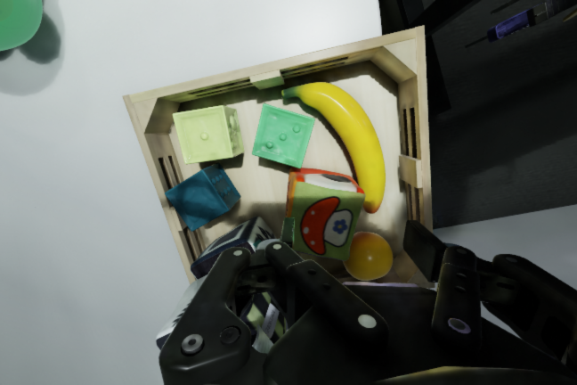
the green block at pixel (279, 145) left-right relation to gripper: left
fingertips to the blue block at pixel (212, 193) (meters): 0.162
pre-approach end effector alignment for the light green block at pixel (209, 143) (meters): left 0.130; up 0.048
the banana at pixel (365, 146) side relative to gripper (left/right): right
gripper approach offset of the green block at pixel (279, 145) (meters): 0.097
